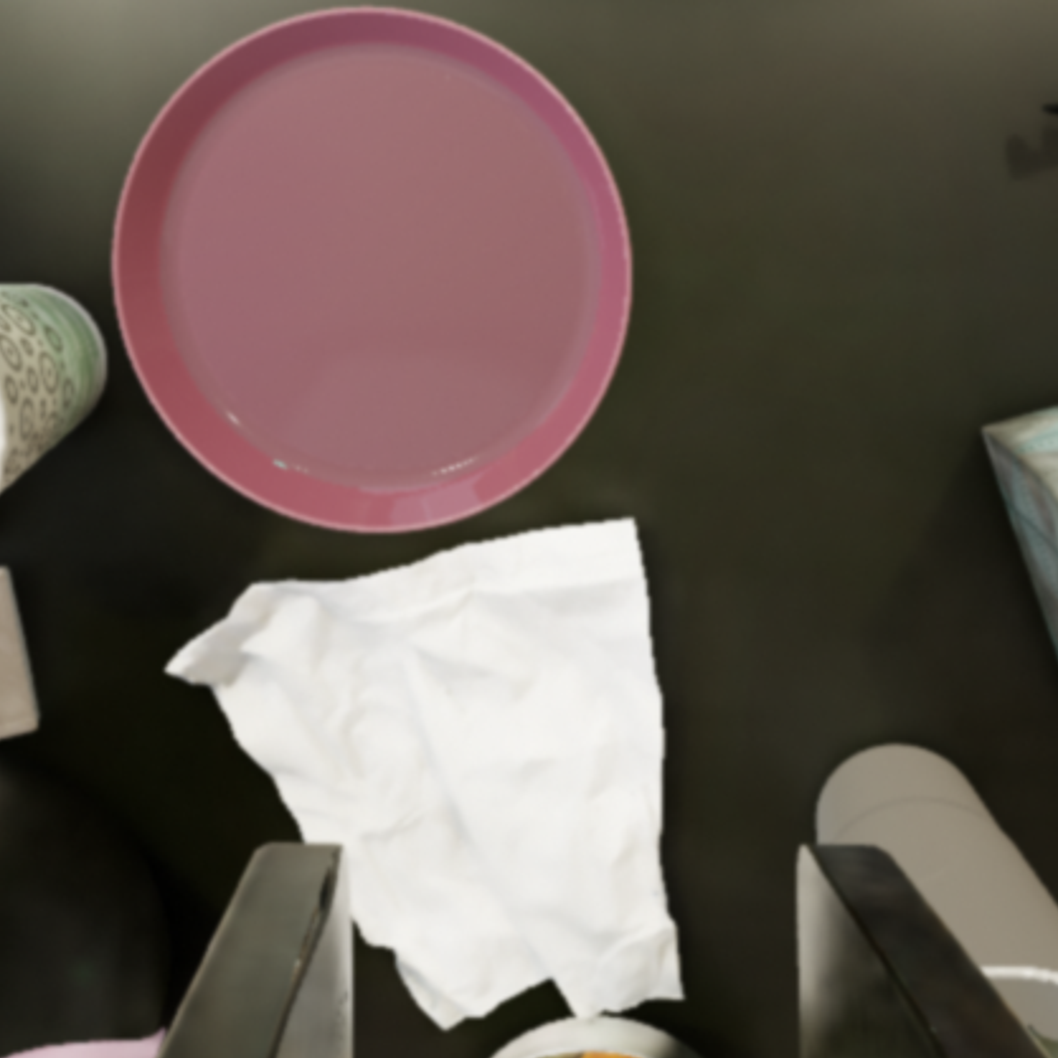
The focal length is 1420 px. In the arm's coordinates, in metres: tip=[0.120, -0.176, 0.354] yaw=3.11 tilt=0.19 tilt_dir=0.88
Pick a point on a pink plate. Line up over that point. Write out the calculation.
Pink plate: at (326, 290)
Where the gripper would land: (639, 297)
Error right in the picture: about -0.114 m
Error up in the picture: about 0.001 m
Picture right, in the arm's axes = (cos(yaw), sin(yaw)) = (cos(3.11), sin(3.11)) = (-1.000, 0.032)
Picture up, in the arm's axes = (-sin(yaw), cos(yaw)) = (-0.032, -1.000)
Move = error right * picture right + error up * picture up = -0.114 * (-1.000, 0.032) + 0.001 * (-0.032, -1.000) = (0.114, -0.005) m
Goal = tip + move = (0.120, -0.176) + (0.114, -0.005) = (0.234, -0.181) m
Distance to move = sqrt(0.114^2 + (-0.005)^2) = 0.114 m
Lined up before the move (within 0.02 m)? 0.114 >= 0.02, so no
